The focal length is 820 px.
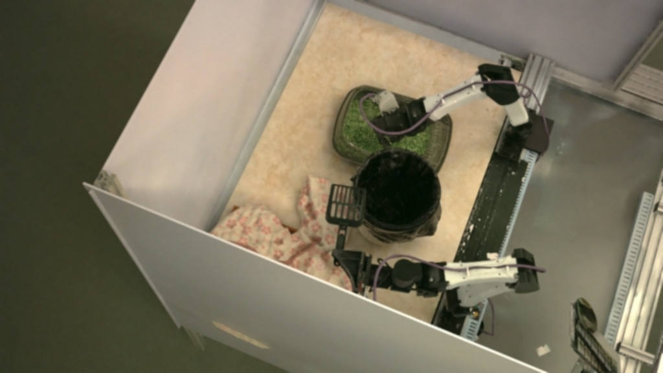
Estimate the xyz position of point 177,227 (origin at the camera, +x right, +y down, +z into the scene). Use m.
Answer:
(-0.282, 0.075, 1.505)

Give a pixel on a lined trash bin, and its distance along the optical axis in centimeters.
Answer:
(390, 220), 248.1 centimeters

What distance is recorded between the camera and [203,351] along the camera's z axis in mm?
3107

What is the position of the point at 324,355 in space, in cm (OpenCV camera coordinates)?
(-1.9, 43.4, 210.7)

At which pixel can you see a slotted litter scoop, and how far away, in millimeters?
(352, 223), 2105 millimeters

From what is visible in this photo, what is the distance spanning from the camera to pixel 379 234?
7.480 ft

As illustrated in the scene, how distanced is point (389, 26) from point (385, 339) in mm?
1406

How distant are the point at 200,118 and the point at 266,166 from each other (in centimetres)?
59.7

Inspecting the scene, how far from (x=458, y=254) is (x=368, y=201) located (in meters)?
0.327

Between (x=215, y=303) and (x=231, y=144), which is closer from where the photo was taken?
(x=215, y=303)

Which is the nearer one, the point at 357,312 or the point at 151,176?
the point at 357,312

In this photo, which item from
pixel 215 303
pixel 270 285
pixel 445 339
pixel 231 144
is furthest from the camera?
pixel 231 144

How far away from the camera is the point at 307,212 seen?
8.133 ft

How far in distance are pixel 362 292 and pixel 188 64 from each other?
0.723 meters

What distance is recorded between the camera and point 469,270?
2.036 m

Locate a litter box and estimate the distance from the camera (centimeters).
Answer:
[353,154], 251.2 centimeters

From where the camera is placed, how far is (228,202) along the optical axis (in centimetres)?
252.3

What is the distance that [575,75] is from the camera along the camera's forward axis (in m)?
2.742

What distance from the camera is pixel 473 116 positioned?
2667 millimetres

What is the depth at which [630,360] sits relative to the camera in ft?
7.878
